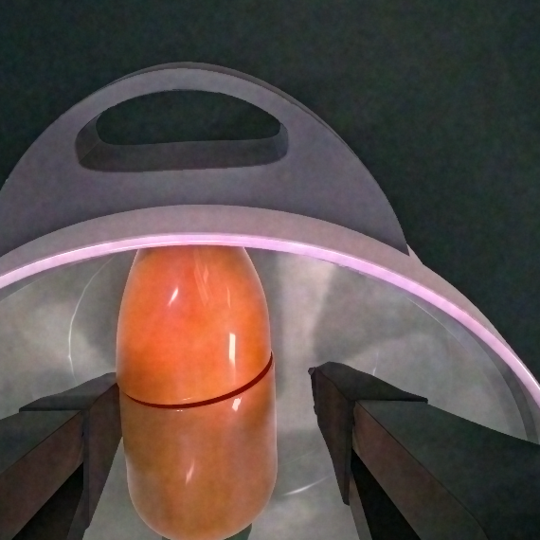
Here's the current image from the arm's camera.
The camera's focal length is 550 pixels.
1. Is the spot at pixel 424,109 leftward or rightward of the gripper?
right
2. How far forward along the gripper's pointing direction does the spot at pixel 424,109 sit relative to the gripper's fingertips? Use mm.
roughly 9 mm
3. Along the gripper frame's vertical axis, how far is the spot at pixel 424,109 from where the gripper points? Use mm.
62 mm up
